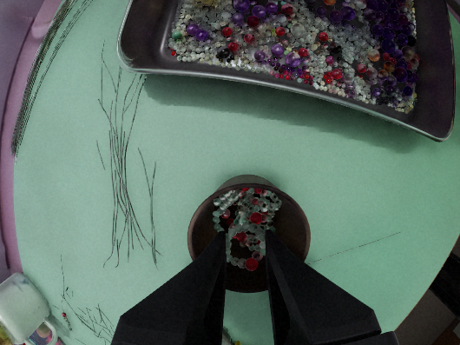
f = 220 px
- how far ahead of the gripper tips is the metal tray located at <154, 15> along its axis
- 0.085 m
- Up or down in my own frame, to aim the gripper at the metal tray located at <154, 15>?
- Up
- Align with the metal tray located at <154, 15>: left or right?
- Left
